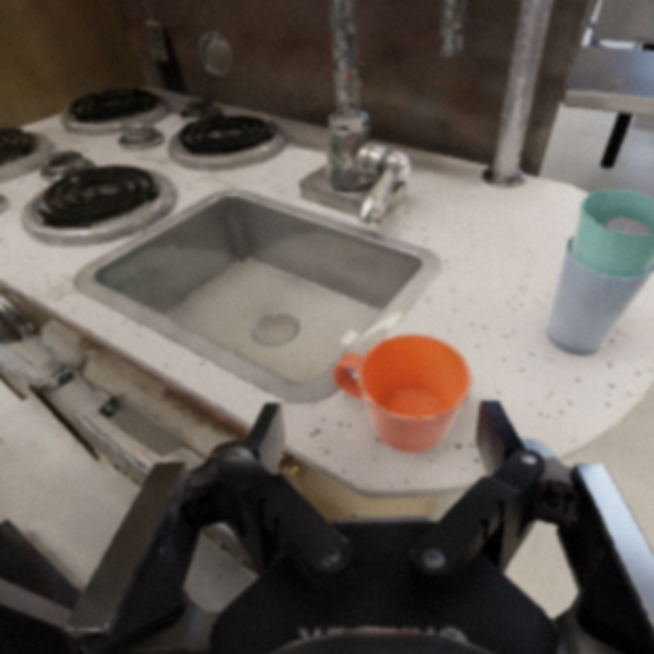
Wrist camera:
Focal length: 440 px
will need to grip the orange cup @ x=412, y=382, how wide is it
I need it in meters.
Somewhere near 0.060 m.
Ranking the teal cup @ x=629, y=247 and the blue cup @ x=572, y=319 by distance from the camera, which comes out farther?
The blue cup sits farther back.
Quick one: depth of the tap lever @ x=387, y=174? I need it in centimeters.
Close to 37.3 cm.
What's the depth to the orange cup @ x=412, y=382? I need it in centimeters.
Roughly 26.3 cm from the viewpoint.
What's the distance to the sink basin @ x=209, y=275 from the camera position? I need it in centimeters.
I'd say 44.9 cm.
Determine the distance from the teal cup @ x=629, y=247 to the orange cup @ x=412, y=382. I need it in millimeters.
About 133 mm.
